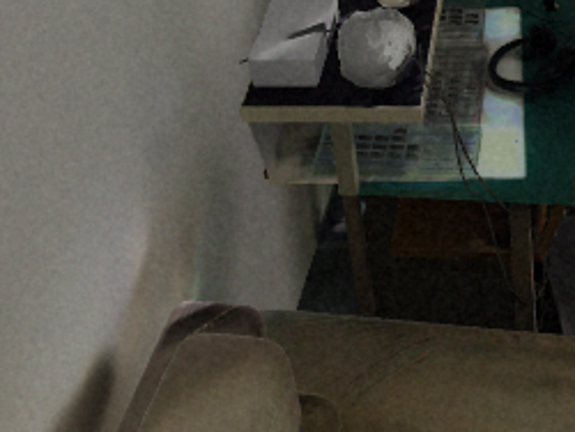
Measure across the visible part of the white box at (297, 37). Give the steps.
Real size ≈ 14.4 cm
Edges: (258, 37), (331, 37)
Apparent size = 331 − 258 = 73 px
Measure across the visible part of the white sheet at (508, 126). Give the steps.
Real size ≈ 8.7 cm
Edges: (480, 126), (524, 126)
Apparent size = 524 − 480 = 44 px
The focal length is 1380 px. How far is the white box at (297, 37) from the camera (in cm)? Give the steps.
Distance = focal length × real size / apparent size = 1380 × 14.4 / 73 = 272.2 cm
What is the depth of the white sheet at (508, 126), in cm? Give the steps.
Distance = focal length × real size / apparent size = 1380 × 8.7 / 44 = 272.9 cm
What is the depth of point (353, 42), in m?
2.62
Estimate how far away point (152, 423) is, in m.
2.12
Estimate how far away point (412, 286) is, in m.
2.85
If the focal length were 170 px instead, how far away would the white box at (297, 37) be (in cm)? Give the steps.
Distance = focal length × real size / apparent size = 170 × 14.4 / 73 = 33.5 cm
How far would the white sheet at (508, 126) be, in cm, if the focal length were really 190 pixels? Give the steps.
Distance = focal length × real size / apparent size = 190 × 8.7 / 44 = 37.6 cm
